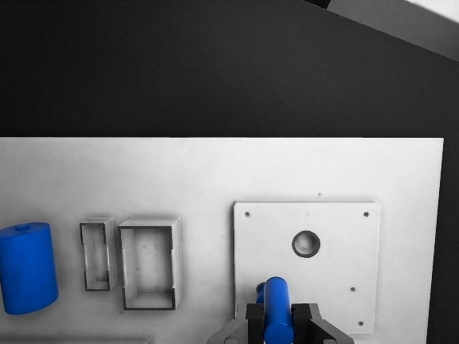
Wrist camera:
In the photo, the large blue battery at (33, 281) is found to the left of the gripper.
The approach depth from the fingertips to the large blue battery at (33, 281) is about 2 in.
